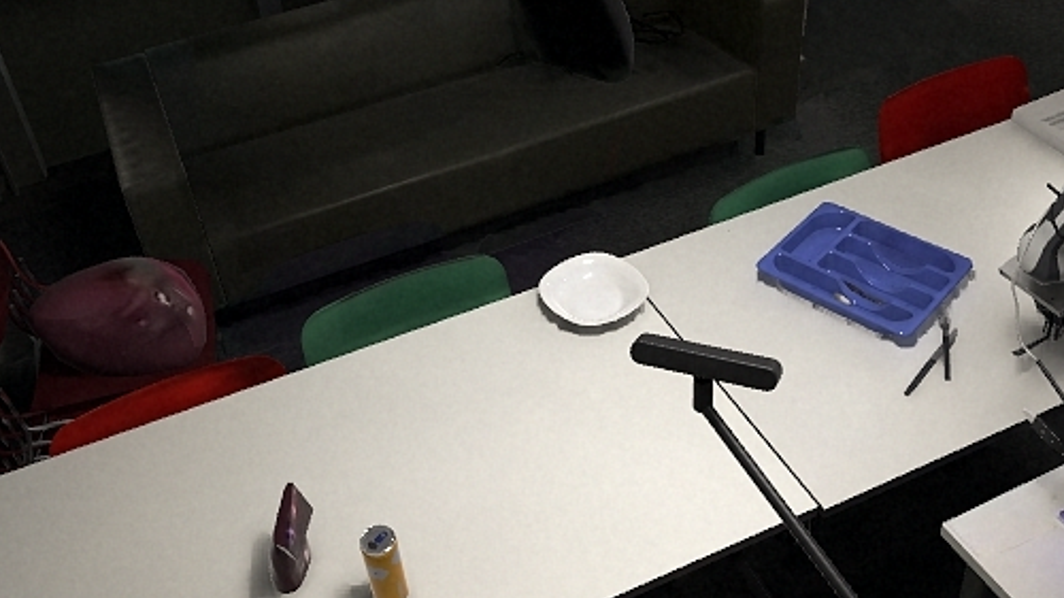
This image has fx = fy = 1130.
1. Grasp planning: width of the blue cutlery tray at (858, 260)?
0.3 m
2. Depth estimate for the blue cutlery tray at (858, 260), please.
2.4 m
